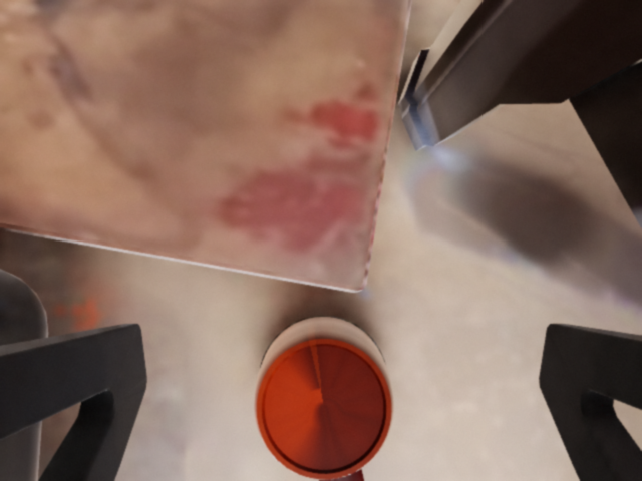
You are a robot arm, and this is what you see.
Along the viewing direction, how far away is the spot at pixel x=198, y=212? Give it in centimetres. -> Approximately 18 cm.
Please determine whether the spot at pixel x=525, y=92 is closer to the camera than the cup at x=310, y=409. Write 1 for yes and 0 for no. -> 1
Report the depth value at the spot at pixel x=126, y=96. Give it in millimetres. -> Approximately 181 mm.
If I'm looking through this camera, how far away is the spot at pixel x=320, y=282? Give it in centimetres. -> Approximately 17 cm.
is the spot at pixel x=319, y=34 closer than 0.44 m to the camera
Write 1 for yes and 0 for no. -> 1
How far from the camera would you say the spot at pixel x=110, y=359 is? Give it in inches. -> Approximately 3 in.
